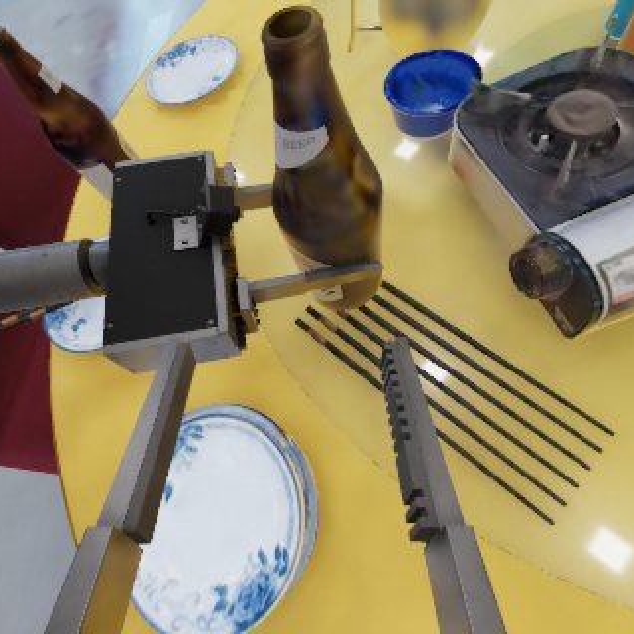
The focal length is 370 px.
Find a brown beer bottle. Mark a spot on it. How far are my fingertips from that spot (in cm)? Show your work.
Where the fingertips would meet: at (288, 352), depth ≈ 12.2 cm
Brown beer bottle: at (327, 187), depth ≈ 20.4 cm
Ahead = object depth − fingertip depth = 20.4 − 12.2 = 8.2 cm
Right of the fingertips ≈ 1.9 cm
Down from the fingertips ≈ -8.3 cm
Straight-line distance = √(ahead² + right² + down²) = √(8.2² + 1.9² + (-8.3)²) = 11.8 cm
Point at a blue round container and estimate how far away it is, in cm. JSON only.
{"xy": [438, 94], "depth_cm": 44.8}
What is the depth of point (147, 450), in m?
0.092
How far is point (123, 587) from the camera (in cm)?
8.1
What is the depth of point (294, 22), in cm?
15.9
